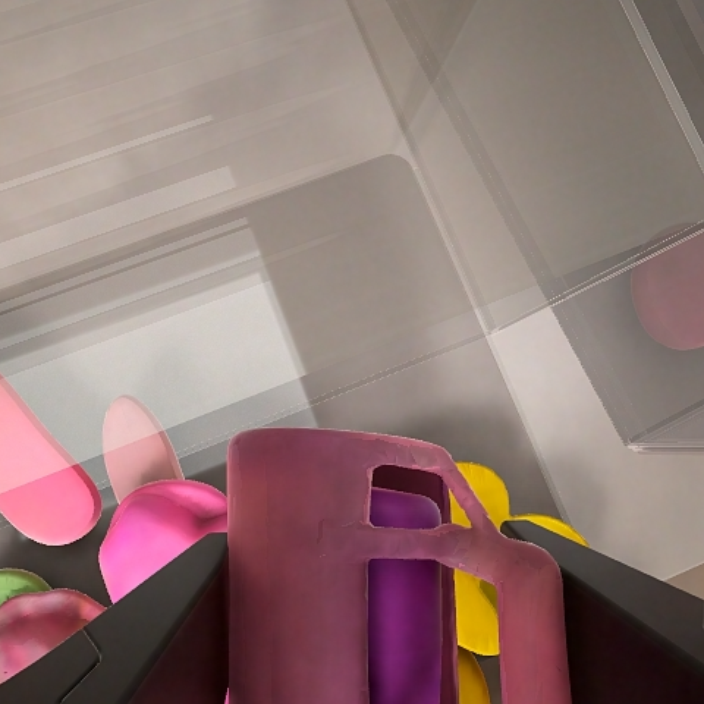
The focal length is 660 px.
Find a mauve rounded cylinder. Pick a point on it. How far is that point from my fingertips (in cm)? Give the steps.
Where the fingertips would meet: at (361, 558), depth ≈ 10.6 cm
Mauve rounded cylinder: at (314, 563), depth ≈ 8.3 cm
Forward = object depth - fingertip depth = 8.3 - 10.6 = -2.3 cm
Right of the fingertips ≈ -0.8 cm
Down from the fingertips ≈ -0.7 cm
Straight-line distance = √(forward² + right² + down²) = √((-2.3)² + (-0.8)² + (-0.7)²) = 2.5 cm
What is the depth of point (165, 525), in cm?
16.7
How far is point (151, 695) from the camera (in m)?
0.063
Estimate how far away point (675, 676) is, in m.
0.062
